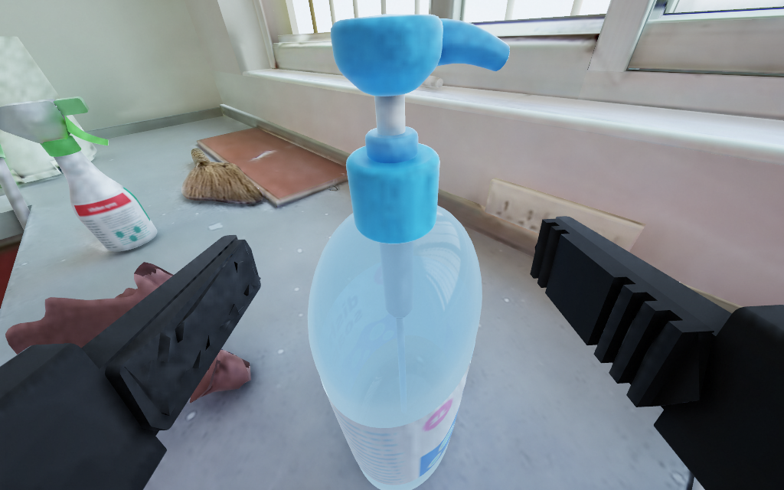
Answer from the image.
fingertips nearer pixel <445, 403> or pixel <418, 477> - pixel <445, 403>
end effector to pixel <411, 43> axial - 1.0 inches
finger alignment to pixel <411, 43> - right by 0.2 inches and up by 1.9 inches
